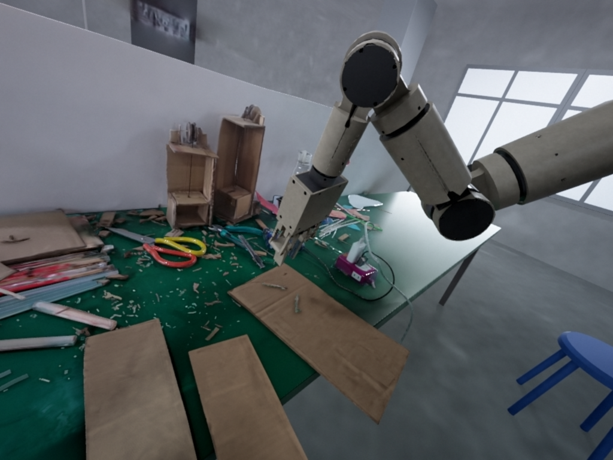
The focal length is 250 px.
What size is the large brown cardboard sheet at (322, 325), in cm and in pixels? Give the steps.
Actual size ~ 34.3 cm
Edge pixels: (262, 273), (394, 388)
Size in pixels = sqrt((394 - 262)**2 + (388 - 273)**2) = 175 px
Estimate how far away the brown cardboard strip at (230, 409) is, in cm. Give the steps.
Actual size ~ 9.4 cm
Edge pixels: (205, 417), (277, 396)
Size in pixels = sqrt((277 - 205)**2 + (417 - 396)**2) = 75 px
Distance from the camera = focal length * actual size / size in pixels = 250 * 9.4 / 75 = 31.3 cm
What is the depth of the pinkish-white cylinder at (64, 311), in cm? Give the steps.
Actual size ~ 12.8 cm
Edge pixels: (33, 303), (116, 325)
Size in pixels = sqrt((116 - 33)**2 + (325 - 303)**2) = 86 px
Distance from the camera = focal length * actual size / size in pixels = 250 * 12.8 / 86 = 37.2 cm
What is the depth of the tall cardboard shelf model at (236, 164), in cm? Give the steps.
Actual size ~ 34.4 cm
Edge pixels: (228, 221), (245, 106)
Size in pixels = sqrt((245 - 228)**2 + (221 - 106)**2) = 116 px
Distance from the camera = focal length * actual size / size in pixels = 250 * 34.4 / 116 = 74.1 cm
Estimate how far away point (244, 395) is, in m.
0.34
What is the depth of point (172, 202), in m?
0.66
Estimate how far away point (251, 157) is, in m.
0.75
